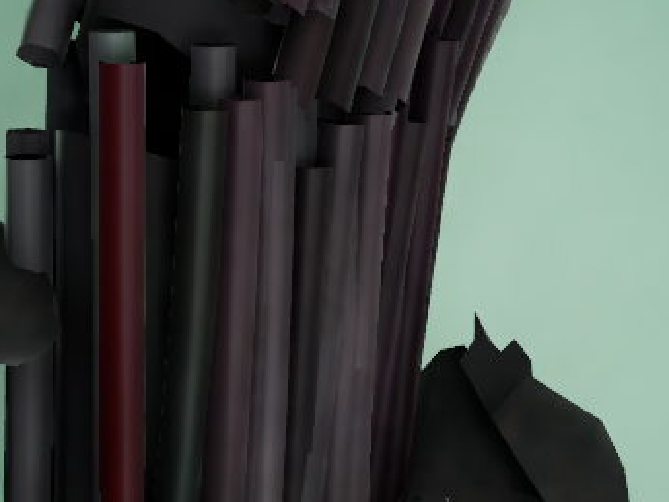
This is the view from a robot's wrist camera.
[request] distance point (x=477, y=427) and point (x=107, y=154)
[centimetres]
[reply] 4.3 cm
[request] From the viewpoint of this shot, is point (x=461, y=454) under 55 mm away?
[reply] no
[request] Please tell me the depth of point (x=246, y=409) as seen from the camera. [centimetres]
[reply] 9.8 cm
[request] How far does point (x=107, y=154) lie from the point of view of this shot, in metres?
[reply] 0.091 m
